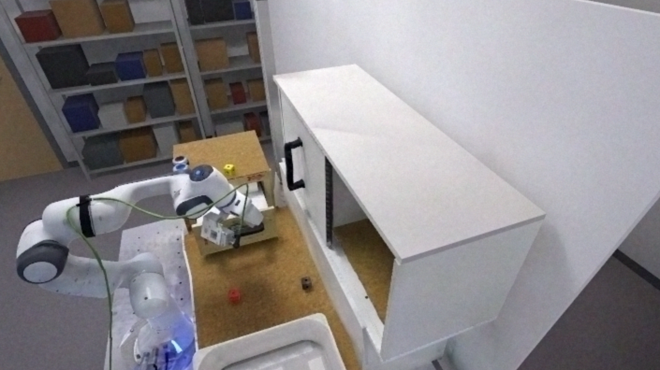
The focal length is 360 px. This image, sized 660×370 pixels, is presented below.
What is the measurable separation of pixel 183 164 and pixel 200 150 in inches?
7.64

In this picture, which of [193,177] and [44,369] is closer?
[193,177]

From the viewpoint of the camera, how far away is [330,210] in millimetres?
1125

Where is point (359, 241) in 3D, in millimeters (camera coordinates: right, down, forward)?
(103, 195, 1249)

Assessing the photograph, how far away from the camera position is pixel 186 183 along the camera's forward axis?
1.095 meters

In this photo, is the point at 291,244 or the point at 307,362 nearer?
the point at 307,362

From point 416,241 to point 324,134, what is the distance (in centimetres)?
47.1

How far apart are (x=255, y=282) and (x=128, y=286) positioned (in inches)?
17.15

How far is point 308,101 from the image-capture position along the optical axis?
124.5 cm

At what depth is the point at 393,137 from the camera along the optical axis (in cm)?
104.5

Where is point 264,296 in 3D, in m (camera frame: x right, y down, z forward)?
(-0.246, 0.420, 1.364)

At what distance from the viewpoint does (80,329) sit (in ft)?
7.822

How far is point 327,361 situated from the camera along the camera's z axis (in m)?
1.154

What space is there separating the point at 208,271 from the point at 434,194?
1.023m

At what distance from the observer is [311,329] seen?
1.189 meters

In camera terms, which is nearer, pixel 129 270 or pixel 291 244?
pixel 129 270

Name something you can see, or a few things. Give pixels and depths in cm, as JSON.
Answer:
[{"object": "sliding cabinet door", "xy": [313, 163], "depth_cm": 115.0}]

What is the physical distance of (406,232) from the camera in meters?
0.742
